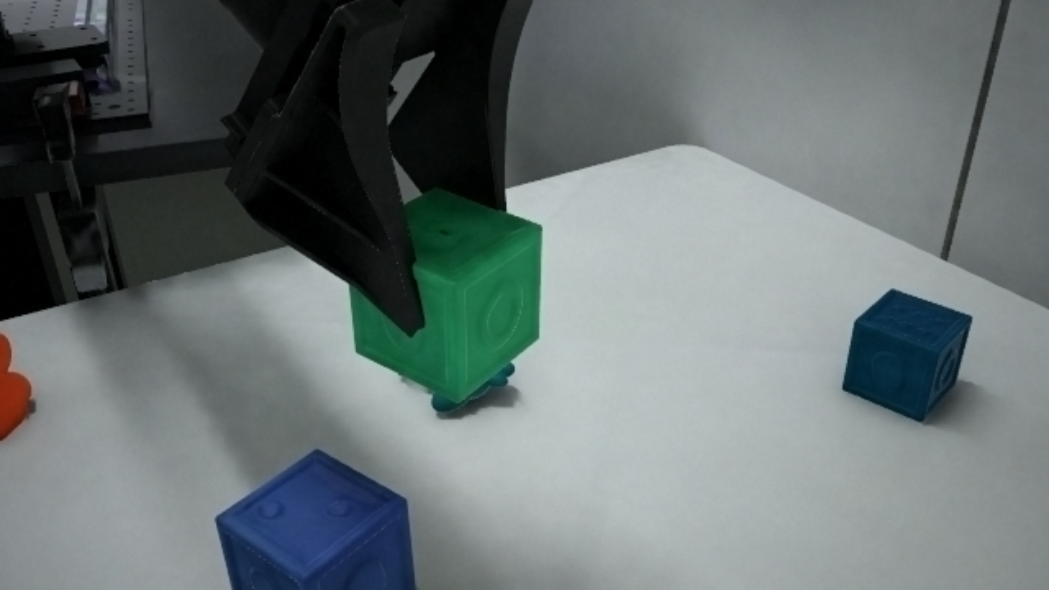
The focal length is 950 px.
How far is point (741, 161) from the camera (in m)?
0.943
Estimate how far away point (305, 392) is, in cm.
61.9
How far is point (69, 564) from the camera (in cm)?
49.1
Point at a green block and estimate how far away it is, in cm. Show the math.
Position in the image: (449, 249)
Endpoints: (410, 380), (494, 210)
Size in pixels = √((494 - 410)² + (380 - 210)²) = 190 px
True size ≈ 7.2 cm
Depth = focal length × true size / size in pixels = 950 × 7.2 / 190 = 36.0 cm
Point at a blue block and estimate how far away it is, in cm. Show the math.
Position in the image: (920, 371)
Endpoints: (886, 407), (923, 300)
Size in pixels = √((923 - 886)² + (407 - 300)²) = 113 px
True size ≈ 7.4 cm
Depth = focal length × true size / size in pixels = 950 × 7.4 / 113 = 62.2 cm
